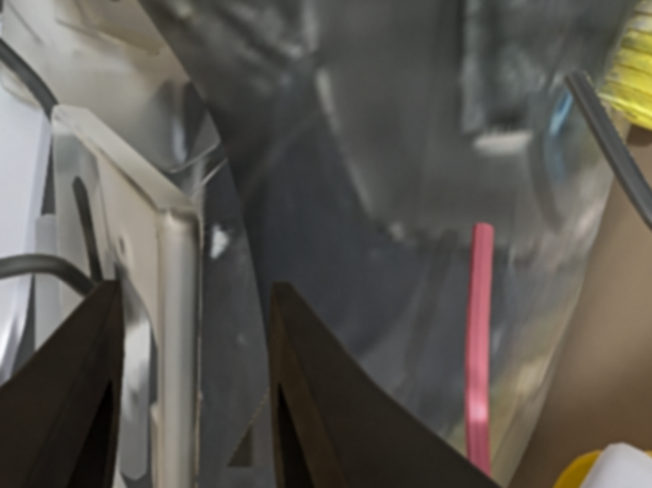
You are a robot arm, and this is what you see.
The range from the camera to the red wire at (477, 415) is 11.2 cm.
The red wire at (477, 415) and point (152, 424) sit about 6.1 cm from each other.
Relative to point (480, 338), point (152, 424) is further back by 2.5 cm.
